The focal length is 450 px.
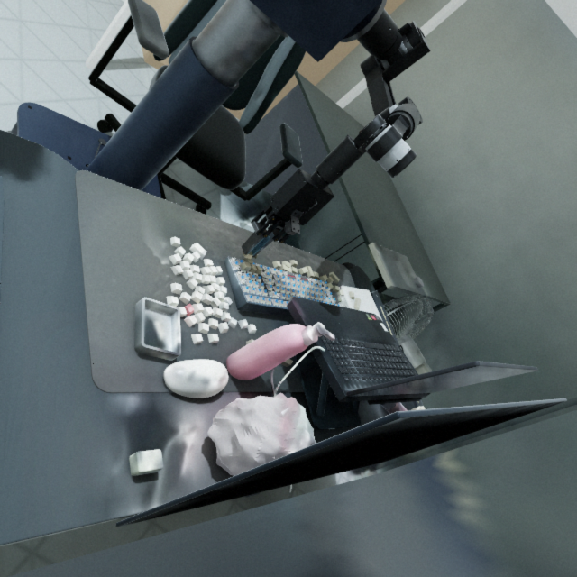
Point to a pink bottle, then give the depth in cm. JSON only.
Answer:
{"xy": [262, 357], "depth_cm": 78.8}

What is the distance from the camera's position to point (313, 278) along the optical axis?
1.268m

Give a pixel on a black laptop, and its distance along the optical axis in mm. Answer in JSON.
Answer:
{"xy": [370, 366], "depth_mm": 968}

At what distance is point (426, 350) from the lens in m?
2.220

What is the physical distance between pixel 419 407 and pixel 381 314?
1.078 ft

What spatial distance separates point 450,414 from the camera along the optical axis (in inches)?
17.72

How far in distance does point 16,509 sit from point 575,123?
7.646ft

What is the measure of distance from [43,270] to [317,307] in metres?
0.543

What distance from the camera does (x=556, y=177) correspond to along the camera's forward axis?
6.463 feet

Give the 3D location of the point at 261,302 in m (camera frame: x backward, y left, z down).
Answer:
(-0.970, 0.059, 0.030)

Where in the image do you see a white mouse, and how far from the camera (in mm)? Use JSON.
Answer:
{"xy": [203, 378], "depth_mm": 748}

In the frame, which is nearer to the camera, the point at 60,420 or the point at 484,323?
the point at 60,420

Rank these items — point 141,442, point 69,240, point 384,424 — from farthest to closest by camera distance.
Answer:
point 69,240 → point 141,442 → point 384,424

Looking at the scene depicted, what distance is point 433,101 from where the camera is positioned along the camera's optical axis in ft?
7.964

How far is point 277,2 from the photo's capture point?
0.956 metres

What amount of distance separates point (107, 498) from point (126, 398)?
139mm

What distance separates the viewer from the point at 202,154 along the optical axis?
169.7cm

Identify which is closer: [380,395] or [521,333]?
[380,395]

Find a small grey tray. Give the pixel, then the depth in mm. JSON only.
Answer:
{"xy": [161, 343], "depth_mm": 759}

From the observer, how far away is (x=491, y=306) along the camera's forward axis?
80.92 inches

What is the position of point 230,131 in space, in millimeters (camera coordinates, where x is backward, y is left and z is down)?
(-1935, 249, -675)
